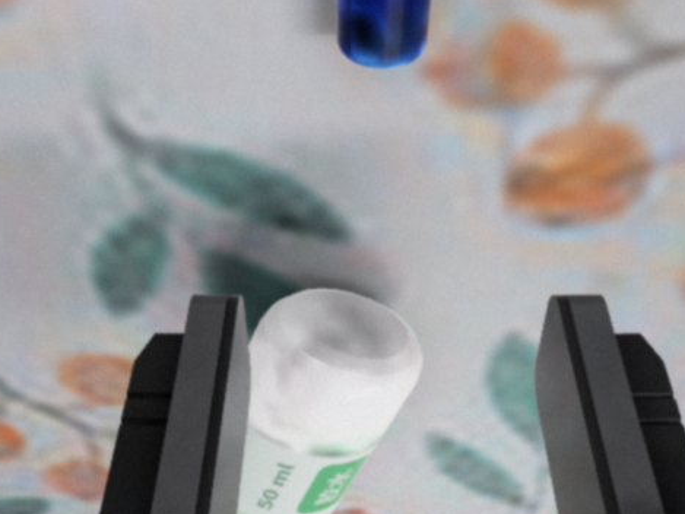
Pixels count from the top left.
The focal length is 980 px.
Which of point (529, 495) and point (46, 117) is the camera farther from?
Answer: Point (529, 495)
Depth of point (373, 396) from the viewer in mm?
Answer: 204mm
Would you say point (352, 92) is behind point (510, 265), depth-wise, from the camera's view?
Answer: No
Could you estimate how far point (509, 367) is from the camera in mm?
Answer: 240mm
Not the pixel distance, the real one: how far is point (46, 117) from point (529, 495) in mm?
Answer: 172mm
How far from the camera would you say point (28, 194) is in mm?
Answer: 203mm
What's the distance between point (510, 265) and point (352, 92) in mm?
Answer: 57mm
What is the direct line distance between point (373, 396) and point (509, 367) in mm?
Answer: 50mm
